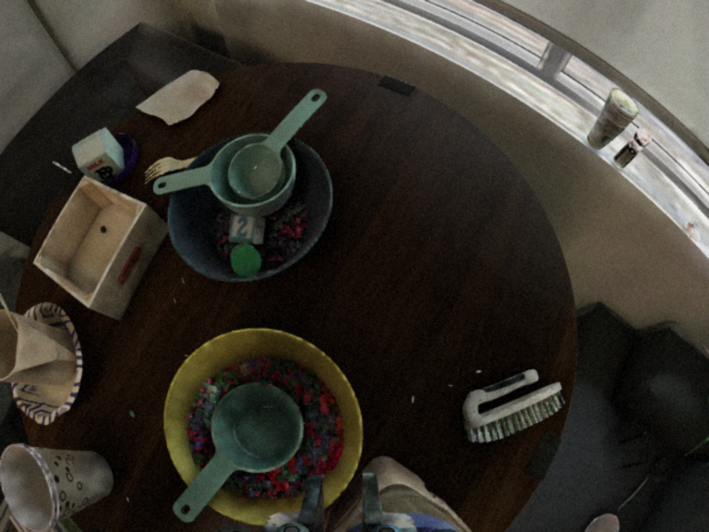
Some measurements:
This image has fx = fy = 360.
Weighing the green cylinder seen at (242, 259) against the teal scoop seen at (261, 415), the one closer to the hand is the teal scoop.
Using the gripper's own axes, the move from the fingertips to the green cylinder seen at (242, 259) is 99 millimetres left, 104 millimetres up and 184 millimetres forward.
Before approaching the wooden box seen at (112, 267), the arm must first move 254 millimetres left and 96 millimetres up.
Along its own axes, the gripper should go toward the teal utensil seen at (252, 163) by 111 millimetres left and 214 millimetres up.
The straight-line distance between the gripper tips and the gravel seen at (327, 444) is 166 millimetres.
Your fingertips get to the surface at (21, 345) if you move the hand 336 millimetres left, 18 millimetres up and 111 millimetres forward.
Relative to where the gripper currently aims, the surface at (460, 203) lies 134 millimetres right and 171 millimetres up.
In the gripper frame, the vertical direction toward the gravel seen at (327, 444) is down.
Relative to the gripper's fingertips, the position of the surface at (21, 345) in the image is higher.
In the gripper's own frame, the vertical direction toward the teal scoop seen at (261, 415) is down.
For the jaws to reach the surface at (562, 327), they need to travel 248 millimetres right, 25 millimetres up and 229 millimetres forward.
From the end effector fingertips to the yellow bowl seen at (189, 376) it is 211 millimetres.
